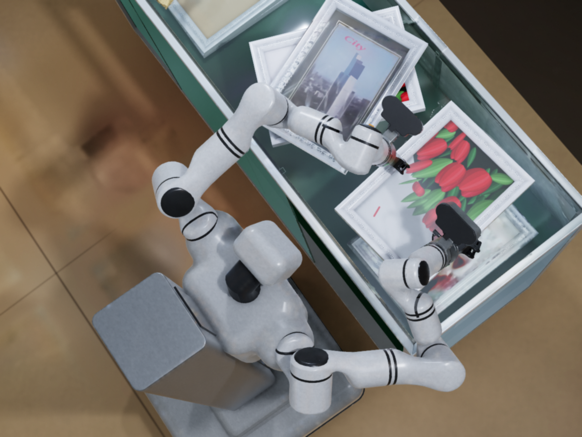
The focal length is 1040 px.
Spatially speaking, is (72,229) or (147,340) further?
(72,229)

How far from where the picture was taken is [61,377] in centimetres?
339.2

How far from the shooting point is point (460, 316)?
88.41 inches

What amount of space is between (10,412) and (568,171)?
196.5 centimetres

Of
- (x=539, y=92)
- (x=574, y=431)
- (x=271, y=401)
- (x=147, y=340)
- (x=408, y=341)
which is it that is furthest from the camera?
(x=539, y=92)

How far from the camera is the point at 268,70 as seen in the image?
239.7 centimetres

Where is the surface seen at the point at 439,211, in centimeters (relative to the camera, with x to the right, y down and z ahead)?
(28.7, -1.3, 201.8)

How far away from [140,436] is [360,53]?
1.569 m

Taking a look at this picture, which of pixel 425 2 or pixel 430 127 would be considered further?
pixel 425 2

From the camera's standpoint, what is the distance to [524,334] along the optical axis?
328.2cm

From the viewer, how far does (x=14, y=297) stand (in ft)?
11.362

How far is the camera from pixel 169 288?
1.919 meters

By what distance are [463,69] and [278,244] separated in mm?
682

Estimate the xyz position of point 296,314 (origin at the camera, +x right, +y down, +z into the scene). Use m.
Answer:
(0.011, 0.191, 2.077)

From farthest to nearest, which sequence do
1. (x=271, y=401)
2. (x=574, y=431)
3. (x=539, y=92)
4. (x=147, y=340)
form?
(x=539, y=92), (x=574, y=431), (x=271, y=401), (x=147, y=340)

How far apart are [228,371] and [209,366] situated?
0.212 metres

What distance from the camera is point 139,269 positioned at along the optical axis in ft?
11.300

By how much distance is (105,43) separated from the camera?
11.901 feet

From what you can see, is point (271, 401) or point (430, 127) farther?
point (271, 401)

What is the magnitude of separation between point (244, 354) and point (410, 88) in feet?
2.344

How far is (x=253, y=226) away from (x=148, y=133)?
5.374 ft

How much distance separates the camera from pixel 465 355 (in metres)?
3.286

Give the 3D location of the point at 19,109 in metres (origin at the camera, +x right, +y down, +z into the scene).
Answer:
(-0.936, -0.377, 3.605)
